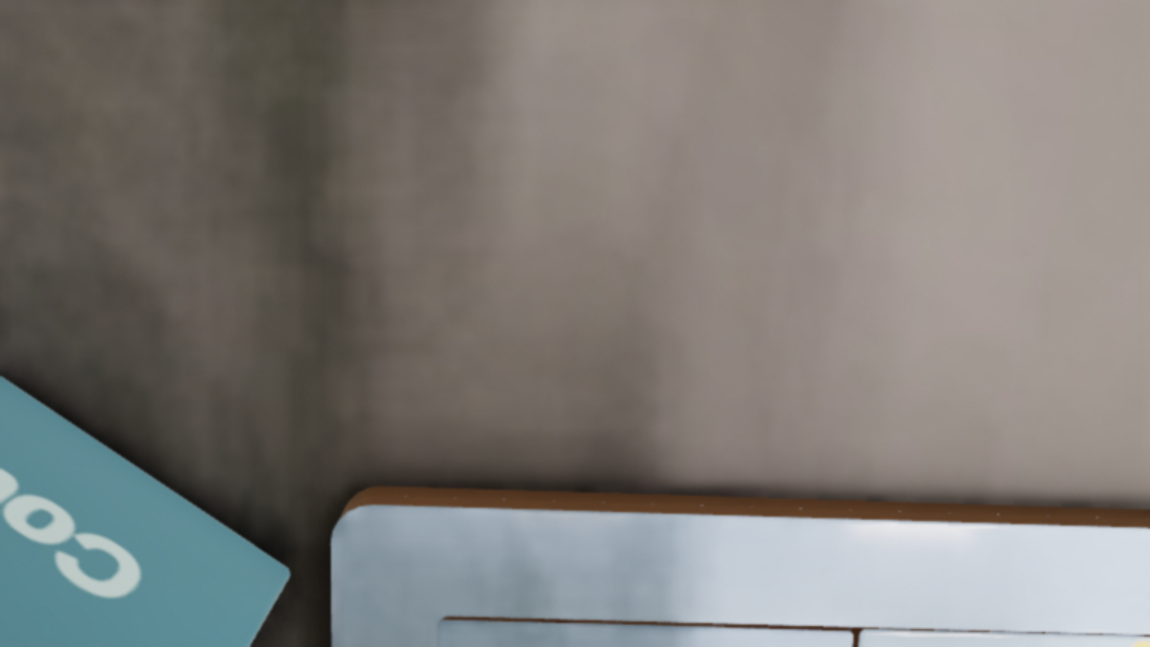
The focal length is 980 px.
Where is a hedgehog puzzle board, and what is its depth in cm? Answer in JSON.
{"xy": [706, 554], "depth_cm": 9.4}
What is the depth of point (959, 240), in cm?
9.4
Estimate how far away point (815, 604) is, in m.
0.095
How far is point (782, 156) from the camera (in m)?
0.092
